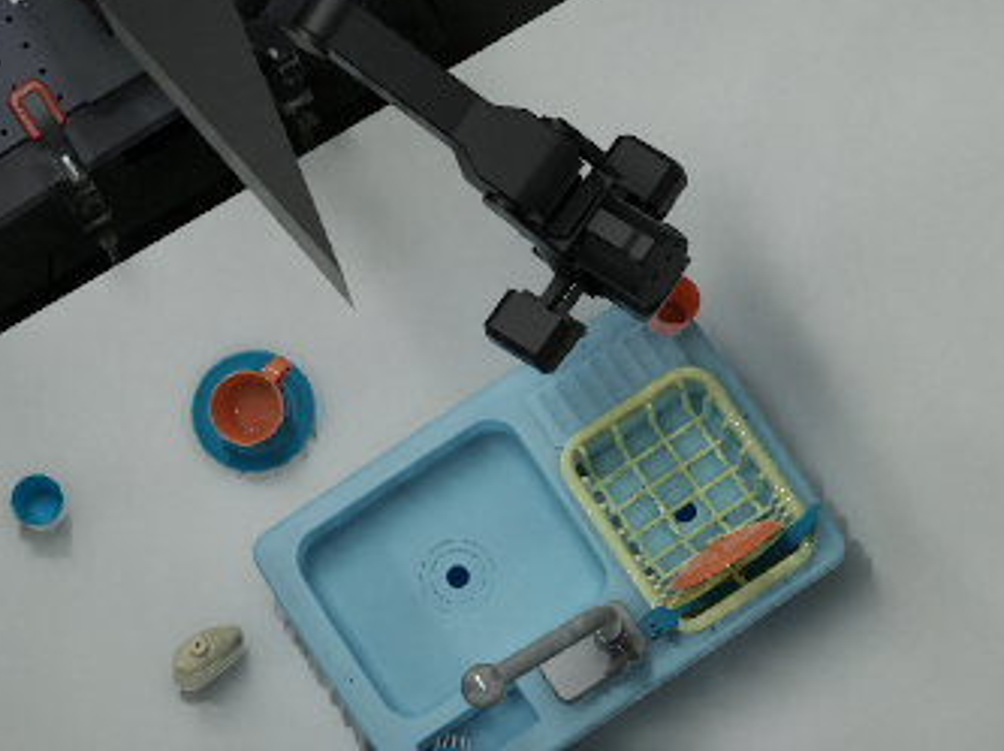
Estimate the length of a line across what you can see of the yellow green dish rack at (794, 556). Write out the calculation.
Real span ≈ 18.5 cm
Edge pixels: (622, 401), (753, 597)
Apparent span = √((753 − 622)² + (597 − 401)²) = 236 px
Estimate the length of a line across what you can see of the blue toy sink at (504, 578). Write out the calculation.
Real span ≈ 39.3 cm
Edge pixels: (334, 693), (758, 410)
Apparent span = √((758 − 334)² + (693 − 410)²) = 510 px
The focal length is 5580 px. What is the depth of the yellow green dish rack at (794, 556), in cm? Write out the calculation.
Depth = focal length × real span ÷ apparent span = 5580 × 18.5 ÷ 236 = 437.4 cm
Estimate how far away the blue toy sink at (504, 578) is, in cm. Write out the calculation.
Depth = focal length × real span ÷ apparent span = 5580 × 39.3 ÷ 510 = 430.0 cm
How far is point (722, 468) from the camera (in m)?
4.40
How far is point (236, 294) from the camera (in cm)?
446.2
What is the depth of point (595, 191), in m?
4.03
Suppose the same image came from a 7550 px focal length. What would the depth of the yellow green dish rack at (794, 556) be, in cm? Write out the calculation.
Depth = focal length × real span ÷ apparent span = 7550 × 18.5 ÷ 236 = 591.8 cm
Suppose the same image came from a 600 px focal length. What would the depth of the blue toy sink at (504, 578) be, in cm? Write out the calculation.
Depth = focal length × real span ÷ apparent span = 600 × 39.3 ÷ 510 = 46.2 cm
